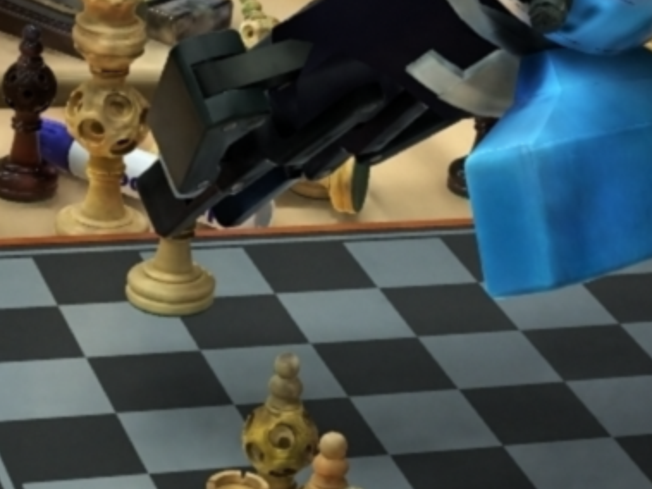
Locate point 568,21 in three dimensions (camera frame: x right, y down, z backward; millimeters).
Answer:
(63, -58, -677)

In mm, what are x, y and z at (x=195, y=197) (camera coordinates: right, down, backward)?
(-40, -15, -798)

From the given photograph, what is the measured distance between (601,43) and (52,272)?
0.987ft

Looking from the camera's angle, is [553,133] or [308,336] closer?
[553,133]

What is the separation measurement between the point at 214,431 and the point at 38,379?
0.208 ft

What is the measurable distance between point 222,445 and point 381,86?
0.141 meters

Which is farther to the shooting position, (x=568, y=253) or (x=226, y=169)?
(x=226, y=169)

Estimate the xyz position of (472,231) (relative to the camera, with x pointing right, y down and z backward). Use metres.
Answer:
(0.056, -0.005, -0.999)

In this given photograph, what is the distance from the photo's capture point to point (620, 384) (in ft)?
2.923

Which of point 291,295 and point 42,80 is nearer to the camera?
point 291,295

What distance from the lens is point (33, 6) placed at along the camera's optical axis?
1.204 meters

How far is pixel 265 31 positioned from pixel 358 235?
0.744 ft

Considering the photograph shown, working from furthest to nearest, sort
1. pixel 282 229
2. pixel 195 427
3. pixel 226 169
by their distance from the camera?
pixel 282 229 → pixel 195 427 → pixel 226 169

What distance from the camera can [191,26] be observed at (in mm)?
1214

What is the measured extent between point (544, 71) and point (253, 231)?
312 mm

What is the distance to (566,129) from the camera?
66.3cm

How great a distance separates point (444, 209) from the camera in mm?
1069

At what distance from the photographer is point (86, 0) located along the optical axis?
0.955 metres

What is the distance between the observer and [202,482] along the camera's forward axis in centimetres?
80.0

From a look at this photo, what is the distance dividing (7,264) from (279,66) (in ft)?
0.763

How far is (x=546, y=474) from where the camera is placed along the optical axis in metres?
0.827

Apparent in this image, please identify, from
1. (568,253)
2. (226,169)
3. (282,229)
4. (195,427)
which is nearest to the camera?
(568,253)

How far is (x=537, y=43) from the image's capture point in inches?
27.22
